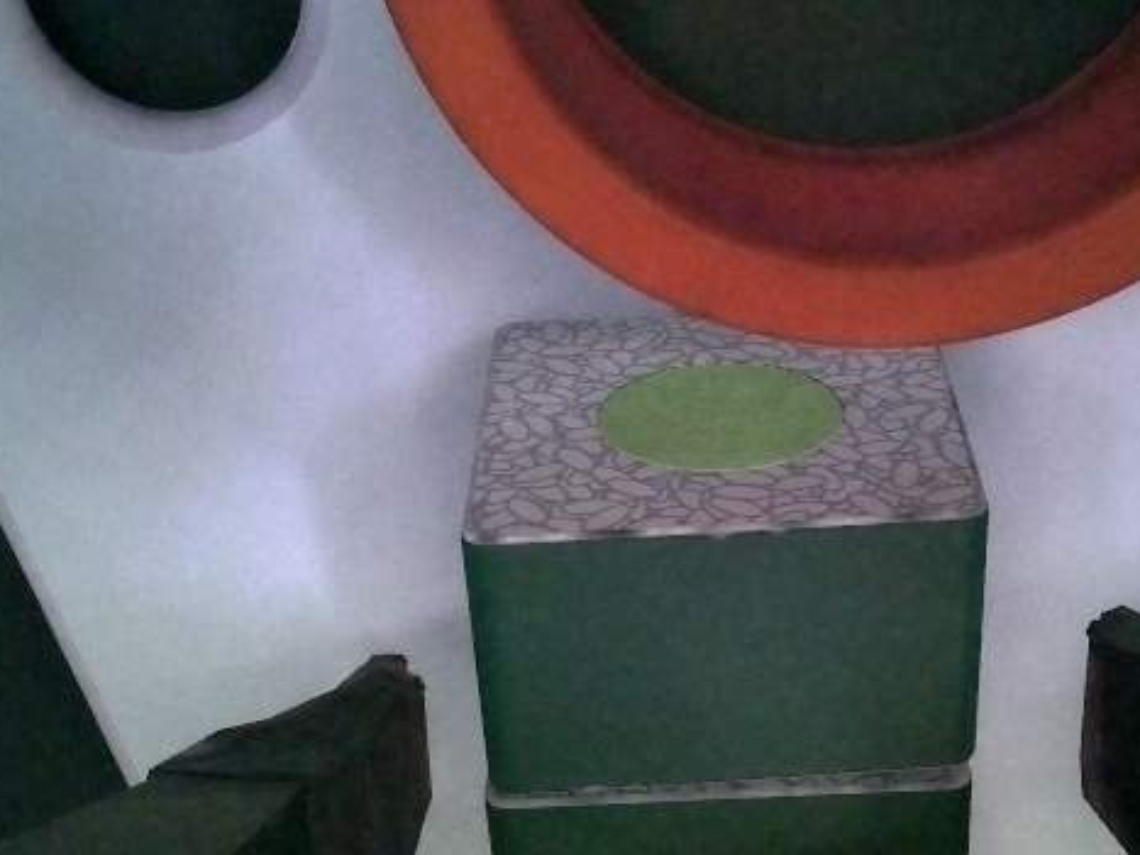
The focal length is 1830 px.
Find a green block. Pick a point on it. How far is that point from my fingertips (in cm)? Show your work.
Where the fingertips would meet: pixel (752, 675), depth ≈ 15.0 cm
Green block: pixel (782, 506), depth ≈ 12.7 cm
Ahead = object depth - fingertip depth = 12.7 - 15.0 = -2.3 cm
Right of the fingertips ≈ 0.2 cm
Down from the fingertips ≈ -1.4 cm
Total distance = √(ahead² + right² + down²) = √((-2.3)² + 0.2² + (-1.4)²) = 2.7 cm
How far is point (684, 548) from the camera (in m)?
0.12
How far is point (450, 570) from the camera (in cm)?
17.1
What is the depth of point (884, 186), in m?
0.13
